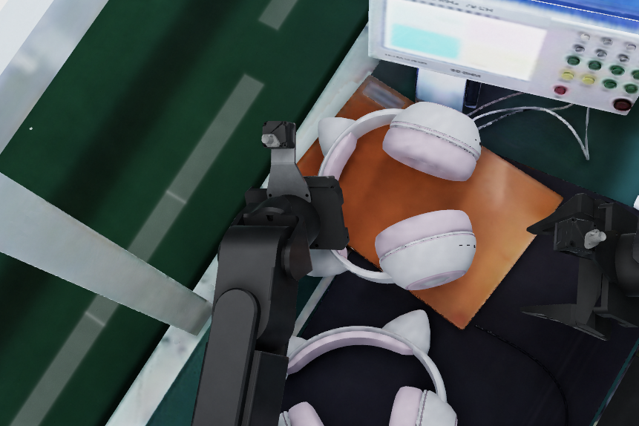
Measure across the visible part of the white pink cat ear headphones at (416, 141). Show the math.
True size: about 17.7 cm
Edges: (319, 141), (480, 141)
Size in the image = 480 - 319 = 161 px
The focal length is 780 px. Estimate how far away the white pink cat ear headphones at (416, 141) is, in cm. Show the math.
Distance from the camera = focal length * true size / size in the image = 780 * 17.7 / 161 = 85.8 cm
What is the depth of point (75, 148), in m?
1.02
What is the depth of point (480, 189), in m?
0.88
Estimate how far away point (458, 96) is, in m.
0.90
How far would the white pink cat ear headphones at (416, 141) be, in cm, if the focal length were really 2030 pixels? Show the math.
Distance from the camera = focal length * true size / size in the image = 2030 * 17.7 / 161 = 223.2 cm
